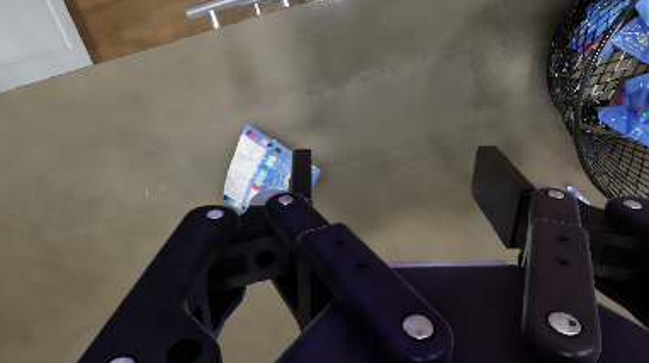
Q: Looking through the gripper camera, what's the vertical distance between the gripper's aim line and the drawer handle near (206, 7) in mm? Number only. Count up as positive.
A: +28
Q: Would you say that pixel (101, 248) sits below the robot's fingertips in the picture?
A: yes
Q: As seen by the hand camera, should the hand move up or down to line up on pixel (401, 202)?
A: down
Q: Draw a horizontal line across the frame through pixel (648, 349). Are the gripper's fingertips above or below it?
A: above
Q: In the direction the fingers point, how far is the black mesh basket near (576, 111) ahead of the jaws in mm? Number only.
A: 70
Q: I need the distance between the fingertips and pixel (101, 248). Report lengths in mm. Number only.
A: 351
